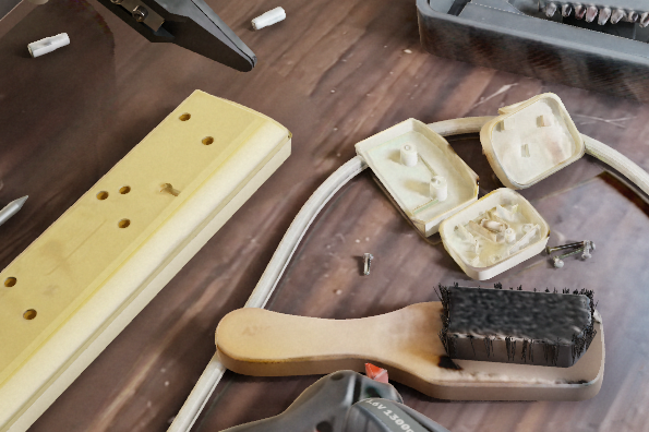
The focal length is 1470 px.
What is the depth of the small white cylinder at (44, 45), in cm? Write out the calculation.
Actual span ≈ 2.4 cm
Endpoints: (29, 51), (68, 37)
Apparent span = √((68 - 29)² + (51 - 37)²) = 41 px
Depth = focal length · actual span / apparent span = 1470 · 2.4 / 41 = 86.0 cm
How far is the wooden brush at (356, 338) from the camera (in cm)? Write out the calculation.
Actual span ≈ 17.8 cm
Endpoints: (215, 337), (604, 342)
Apparent span = √((604 - 215)² + (342 - 337)²) = 389 px
Depth = focal length · actual span / apparent span = 1470 · 17.8 / 389 = 67.3 cm
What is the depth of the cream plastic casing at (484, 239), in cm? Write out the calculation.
Actual span ≈ 5.0 cm
Endpoints: (453, 258), (535, 210)
Apparent span = √((535 - 453)² + (258 - 210)²) = 95 px
Depth = focal length · actual span / apparent span = 1470 · 5.0 / 95 = 77.4 cm
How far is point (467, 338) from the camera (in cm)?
65.5
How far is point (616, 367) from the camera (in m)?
0.679
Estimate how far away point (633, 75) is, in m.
0.797
